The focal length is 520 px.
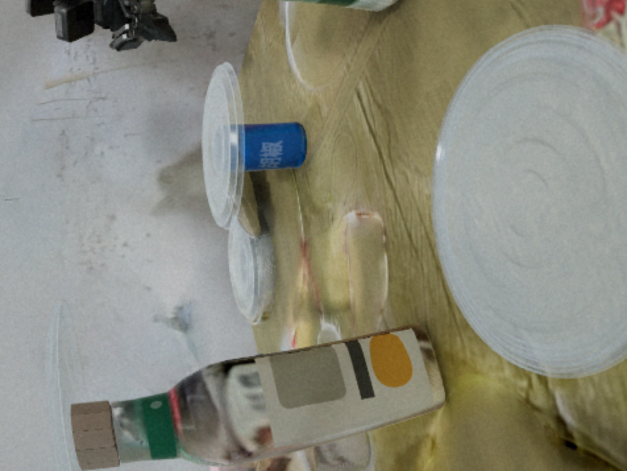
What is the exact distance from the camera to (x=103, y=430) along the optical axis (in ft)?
0.735

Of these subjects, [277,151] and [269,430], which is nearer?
[269,430]

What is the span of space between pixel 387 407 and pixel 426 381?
28mm

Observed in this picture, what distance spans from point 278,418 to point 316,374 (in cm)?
3.1

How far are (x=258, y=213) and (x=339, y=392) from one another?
1.142 feet

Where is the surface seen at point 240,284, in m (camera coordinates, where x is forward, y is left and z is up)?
(0.627, 0.088, -0.059)

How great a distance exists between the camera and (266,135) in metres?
0.438

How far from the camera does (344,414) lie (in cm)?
25.3

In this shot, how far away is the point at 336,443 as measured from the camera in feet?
1.197

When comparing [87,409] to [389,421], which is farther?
[389,421]

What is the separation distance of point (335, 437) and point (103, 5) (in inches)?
20.45

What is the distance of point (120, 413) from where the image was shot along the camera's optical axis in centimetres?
23.2

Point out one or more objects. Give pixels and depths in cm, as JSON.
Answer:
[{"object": "sauce bottle", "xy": [349, 404], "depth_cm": 25.6}]

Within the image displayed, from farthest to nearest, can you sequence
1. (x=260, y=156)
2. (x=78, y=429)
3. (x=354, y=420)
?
(x=260, y=156) > (x=354, y=420) > (x=78, y=429)

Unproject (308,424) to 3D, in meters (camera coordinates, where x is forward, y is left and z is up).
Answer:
(0.245, 0.003, -0.092)

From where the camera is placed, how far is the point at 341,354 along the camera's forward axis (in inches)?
10.55

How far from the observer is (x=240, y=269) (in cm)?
61.9

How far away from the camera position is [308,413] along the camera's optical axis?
0.247 m
